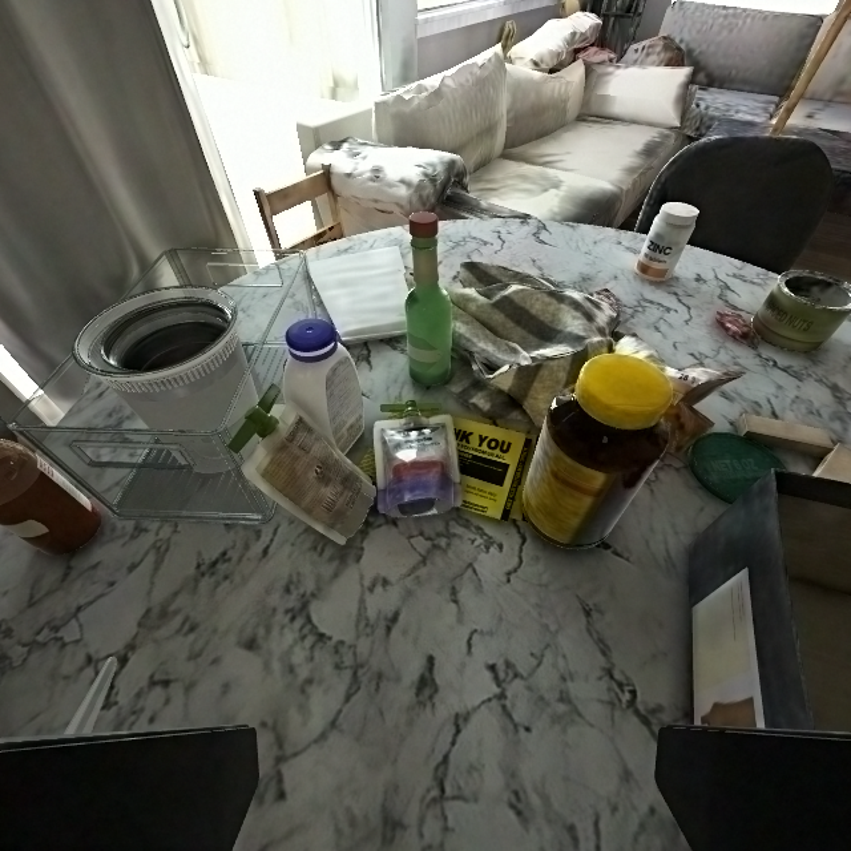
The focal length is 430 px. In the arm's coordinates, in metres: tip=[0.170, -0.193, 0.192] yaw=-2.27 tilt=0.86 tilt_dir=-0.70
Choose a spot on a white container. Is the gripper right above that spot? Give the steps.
White container: pixel (205, 374)
Spot straight below the gripper: (436, 781)
Gap right in the picture ≈ -0.175 m
Gap up in the picture ≈ 0.236 m
Picture right, in the arm's axes = (cos(yaw), sin(yaw)) = (cos(-2.27), sin(-2.27)) = (-0.644, -0.765)
Picture up, in the arm's axes = (-sin(yaw), cos(yaw)) = (0.765, -0.644)
Move = gap right * picture right + gap up * picture up = -0.175 * (-0.644, -0.765) + 0.236 * (0.765, -0.644) = (0.293, -0.018) m
New position = tip + move = (0.170, -0.193) + (0.293, -0.018) = (0.463, -0.211) m
Length of the move = sqrt(0.293^2 + (-0.018)^2) = 0.294 m
Lined up (within 0.02 m)? 0.294 >= 0.02, so no
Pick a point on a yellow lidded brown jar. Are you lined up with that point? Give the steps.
Yellow lidded brown jar: pixel (593, 458)
Spot straight below the gripper: (436, 781)
Gap right in the picture ≈ 0.099 m
Gap up in the picture ≈ 0.155 m
Picture right, in the arm's axes = (cos(yaw), sin(yaw)) = (cos(-2.27), sin(-2.27)) = (-0.644, -0.765)
Picture up, in the arm's axes = (-sin(yaw), cos(yaw)) = (0.765, -0.644)
Move = gap right * picture right + gap up * picture up = 0.099 * (-0.644, -0.765) + 0.155 * (0.765, -0.644) = (0.055, -0.176) m
New position = tip + move = (0.170, -0.193) + (0.055, -0.176) = (0.225, -0.369) m
Length of the move = sqrt(0.055^2 + (-0.176)^2) = 0.184 m
Lined up (within 0.02 m)? 0.184 >= 0.02, so no
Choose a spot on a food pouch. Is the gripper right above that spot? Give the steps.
Food pouch: pixel (326, 495)
Spot straight below the gripper: (436, 781)
Gap right in the picture ≈ -0.085 m
Gap up in the picture ≈ 0.173 m
Picture right, in the arm's axes = (cos(yaw), sin(yaw)) = (cos(-2.27), sin(-2.27)) = (-0.644, -0.765)
Picture up, in the arm's axes = (-sin(yaw), cos(yaw)) = (0.765, -0.644)
Move = gap right * picture right + gap up * picture up = -0.085 * (-0.644, -0.765) + 0.173 * (0.765, -0.644) = (0.187, -0.046) m
New position = tip + move = (0.170, -0.193) + (0.187, -0.046) = (0.357, -0.239) m
Length of the move = sqrt(0.187^2 + (-0.046)^2) = 0.193 m
Lined up (within 0.02 m)? 0.193 >= 0.02, so no
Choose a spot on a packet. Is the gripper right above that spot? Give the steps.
Packet: pixel (420, 467)
Spot straight below the gripper: (436, 781)
Gap right in the picture ≈ -0.012 m
Gap up in the picture ≈ 0.216 m
Picture right, in the arm's axes = (cos(yaw), sin(yaw)) = (cos(-2.27), sin(-2.27)) = (-0.644, -0.765)
Picture up, in the arm's axes = (-sin(yaw), cos(yaw)) = (0.765, -0.644)
Move = gap right * picture right + gap up * picture up = -0.012 * (-0.644, -0.765) + 0.216 * (0.765, -0.644) = (0.173, -0.130) m
New position = tip + move = (0.170, -0.193) + (0.173, -0.130) = (0.343, -0.323) m
Length of the move = sqrt(0.173^2 + (-0.130)^2) = 0.216 m
Lined up (within 0.02 m)? 0.216 >= 0.02, so no
